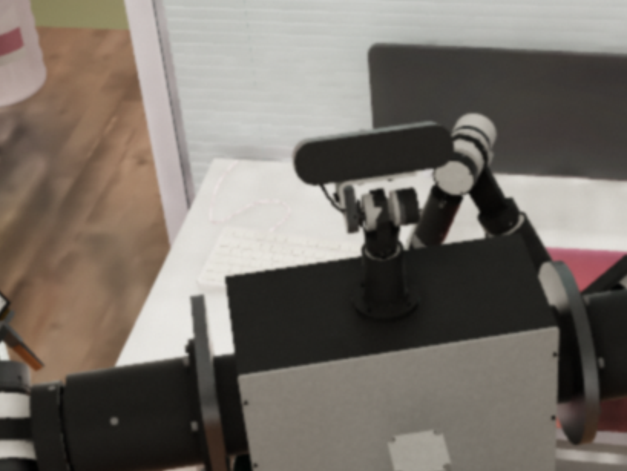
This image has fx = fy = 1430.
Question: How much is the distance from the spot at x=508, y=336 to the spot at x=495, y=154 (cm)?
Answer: 102 cm

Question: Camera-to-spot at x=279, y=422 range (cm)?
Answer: 147 cm

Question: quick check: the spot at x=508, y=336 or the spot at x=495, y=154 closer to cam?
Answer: the spot at x=508, y=336

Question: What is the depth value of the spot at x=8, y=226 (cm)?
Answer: 375 cm

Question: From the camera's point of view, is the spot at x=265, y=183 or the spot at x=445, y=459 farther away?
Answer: the spot at x=265, y=183

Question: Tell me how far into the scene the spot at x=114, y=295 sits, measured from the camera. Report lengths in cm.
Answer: 349 cm

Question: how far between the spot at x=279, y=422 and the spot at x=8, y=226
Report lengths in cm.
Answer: 241 cm

